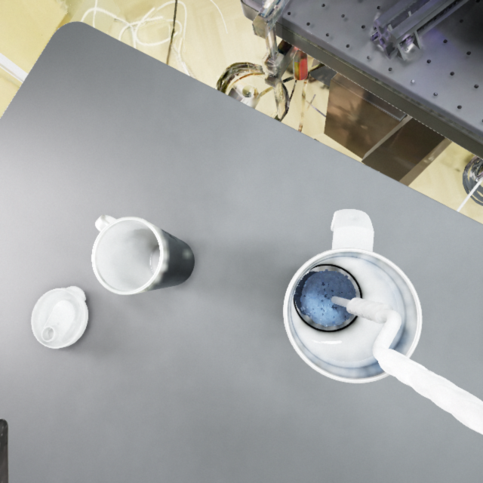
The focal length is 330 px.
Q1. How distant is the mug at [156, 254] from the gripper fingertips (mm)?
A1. 425 millimetres.

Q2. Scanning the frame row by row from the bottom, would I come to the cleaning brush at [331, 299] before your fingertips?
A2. No.

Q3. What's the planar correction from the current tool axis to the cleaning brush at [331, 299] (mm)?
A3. 92 millimetres to the right, then 19 millimetres down.

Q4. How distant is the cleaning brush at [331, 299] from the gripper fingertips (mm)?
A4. 288 millimetres.

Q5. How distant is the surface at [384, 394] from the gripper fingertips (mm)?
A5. 404 millimetres.

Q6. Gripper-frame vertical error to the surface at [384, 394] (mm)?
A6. 146 millimetres down.

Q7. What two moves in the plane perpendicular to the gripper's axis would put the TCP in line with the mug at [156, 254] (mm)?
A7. 124 millimetres to the left, then 23 millimetres up.

